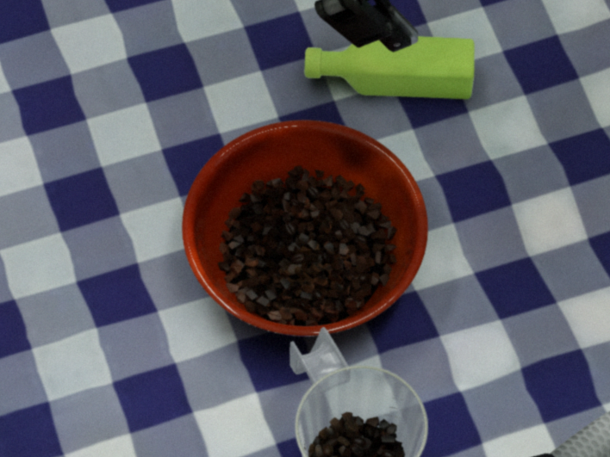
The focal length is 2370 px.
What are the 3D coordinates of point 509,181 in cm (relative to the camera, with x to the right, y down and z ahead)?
(14.4, -3.3, 166.2)

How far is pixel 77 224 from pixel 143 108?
0.104 metres

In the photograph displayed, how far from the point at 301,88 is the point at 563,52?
7.59 inches

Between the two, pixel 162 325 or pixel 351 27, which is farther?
pixel 162 325

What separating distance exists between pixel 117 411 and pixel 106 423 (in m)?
0.011

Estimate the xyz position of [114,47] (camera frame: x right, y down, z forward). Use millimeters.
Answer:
(-138, -131, 1712)

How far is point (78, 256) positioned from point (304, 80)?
212 mm

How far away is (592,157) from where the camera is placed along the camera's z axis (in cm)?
167.2

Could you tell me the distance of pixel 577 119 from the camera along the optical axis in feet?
5.534

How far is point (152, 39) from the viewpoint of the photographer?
5.630ft

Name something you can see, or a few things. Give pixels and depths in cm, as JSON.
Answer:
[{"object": "clear measuring cup", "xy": [356, 396], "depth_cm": 152.5}, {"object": "dark brown chunks", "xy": [252, 282], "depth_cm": 160.1}, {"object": "green bottle", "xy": [438, 61], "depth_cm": 166.9}, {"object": "red bowl", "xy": [354, 163], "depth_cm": 162.7}]

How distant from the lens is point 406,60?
1.669 meters

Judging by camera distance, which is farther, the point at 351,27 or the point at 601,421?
the point at 351,27

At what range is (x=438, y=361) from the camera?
159.4 centimetres

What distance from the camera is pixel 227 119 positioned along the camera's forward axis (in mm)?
1684

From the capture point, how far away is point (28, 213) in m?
1.645

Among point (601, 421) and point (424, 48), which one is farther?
point (424, 48)

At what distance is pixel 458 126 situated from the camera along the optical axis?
1.683 m
